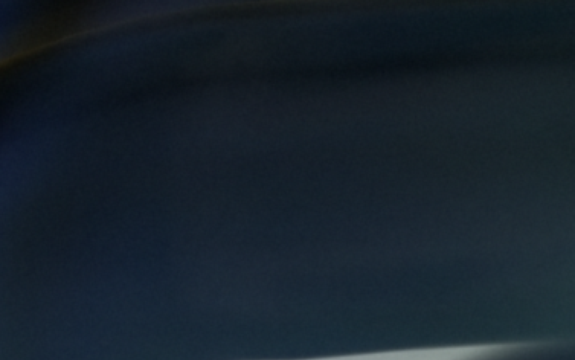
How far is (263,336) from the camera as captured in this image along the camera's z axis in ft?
0.186

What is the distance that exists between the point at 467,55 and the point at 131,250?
0.72 inches

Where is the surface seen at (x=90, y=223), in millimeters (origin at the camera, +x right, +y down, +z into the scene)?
(-9, 2, 60)

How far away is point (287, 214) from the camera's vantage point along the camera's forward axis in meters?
0.057

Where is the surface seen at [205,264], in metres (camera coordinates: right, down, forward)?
(-0.004, 0.004, 0.057)

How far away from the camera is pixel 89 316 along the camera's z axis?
5.9 centimetres

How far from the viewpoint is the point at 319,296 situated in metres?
0.056

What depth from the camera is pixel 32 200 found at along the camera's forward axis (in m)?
0.062

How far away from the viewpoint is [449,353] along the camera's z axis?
0.057 metres

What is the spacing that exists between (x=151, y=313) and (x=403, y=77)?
0.016m

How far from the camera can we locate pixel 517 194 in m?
0.057

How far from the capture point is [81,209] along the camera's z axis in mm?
60

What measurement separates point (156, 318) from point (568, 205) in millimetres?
20

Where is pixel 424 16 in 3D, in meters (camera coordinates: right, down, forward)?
(0.006, -0.008, 0.058)

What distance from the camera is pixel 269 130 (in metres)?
0.059
